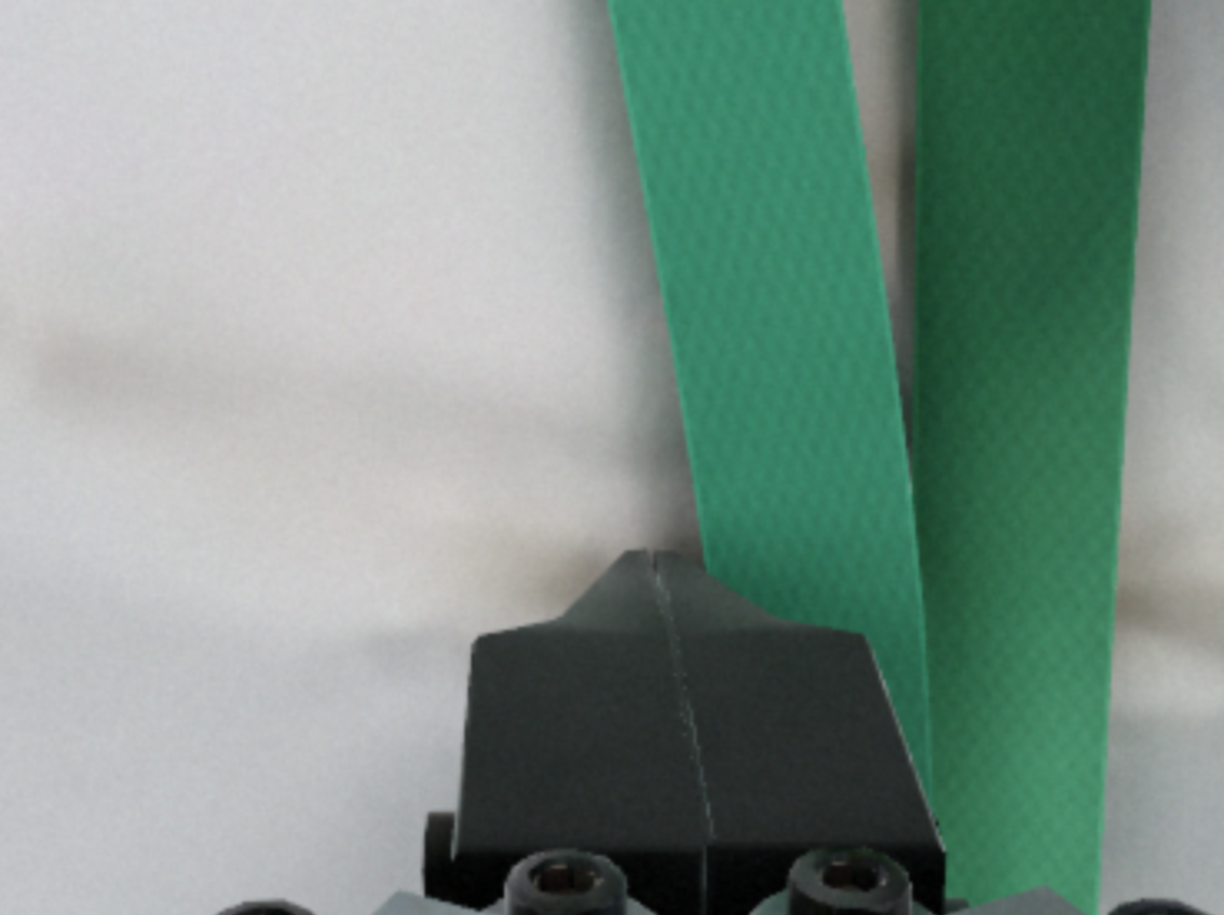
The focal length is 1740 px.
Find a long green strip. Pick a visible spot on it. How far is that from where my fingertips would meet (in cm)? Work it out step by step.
Where the fingertips would meet: pixel (651, 577), depth: about 14.8 cm
Long green strip: pixel (777, 432), depth: about 13.0 cm
Forward = object depth - fingertip depth = 13.0 - 14.8 = -1.8 cm
Right of the fingertips: about 0.9 cm
Down from the fingertips: about -1.3 cm
Distance = sqrt(forward^2 + right^2 + down^2) = sqrt((-1.8)^2 + 0.9^2 + (-1.3)^2) = 2.4 cm
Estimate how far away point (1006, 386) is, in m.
0.134
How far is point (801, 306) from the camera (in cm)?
12.7
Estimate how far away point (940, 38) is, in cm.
12.6
